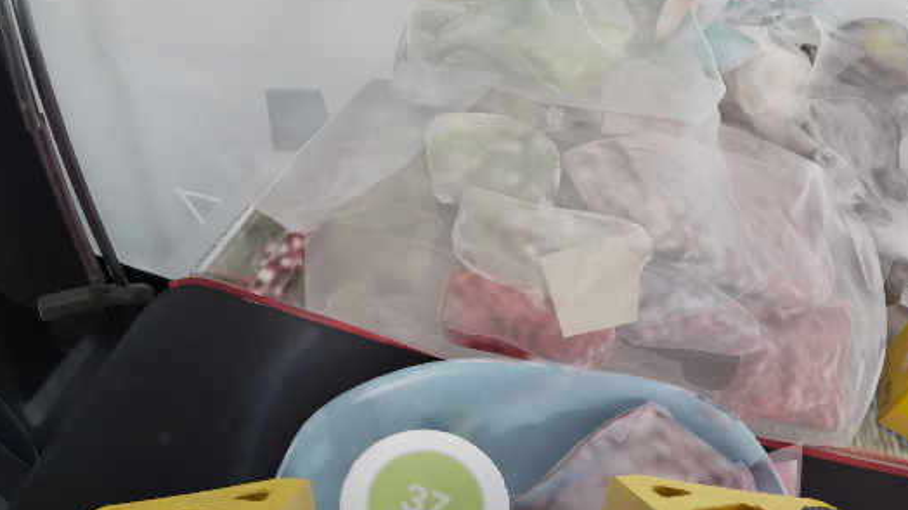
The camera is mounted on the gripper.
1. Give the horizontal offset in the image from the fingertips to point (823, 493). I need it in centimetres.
12.7 cm right.
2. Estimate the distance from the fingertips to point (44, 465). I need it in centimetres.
Roughly 14.3 cm.
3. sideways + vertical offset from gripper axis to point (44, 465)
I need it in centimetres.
13.2 cm left, then 3.6 cm down.
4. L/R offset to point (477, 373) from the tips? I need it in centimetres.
0.7 cm right.
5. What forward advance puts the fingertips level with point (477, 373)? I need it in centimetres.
Roughly 5.8 cm.
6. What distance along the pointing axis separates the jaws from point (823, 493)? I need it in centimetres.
Roughly 4.0 cm.
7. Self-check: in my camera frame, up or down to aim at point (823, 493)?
Down.
